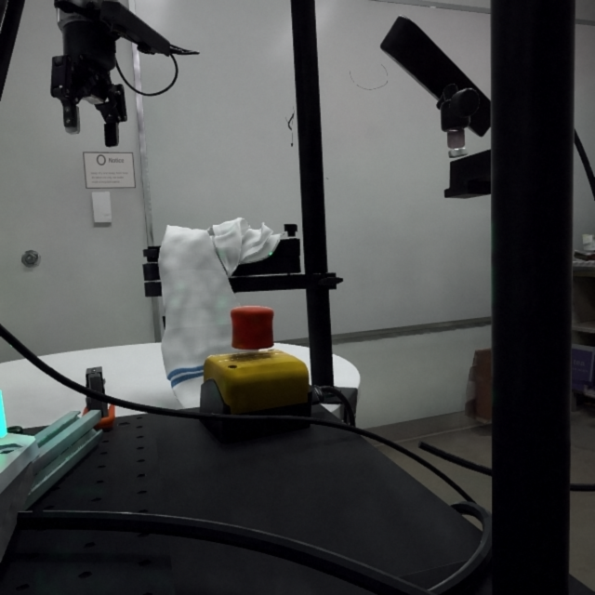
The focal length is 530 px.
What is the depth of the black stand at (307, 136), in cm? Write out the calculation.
Actual span ≈ 3.5 cm
Edges: (297, 137), (321, 136)
Span in the image = sqrt((321 - 297)^2 + (137 - 136)^2) = 24 px
Depth = focal length * actual span / span in the image = 530 * 3.5 / 24 = 77.3 cm
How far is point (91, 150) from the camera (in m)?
2.012
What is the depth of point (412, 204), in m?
2.476
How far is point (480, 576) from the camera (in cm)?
23.5
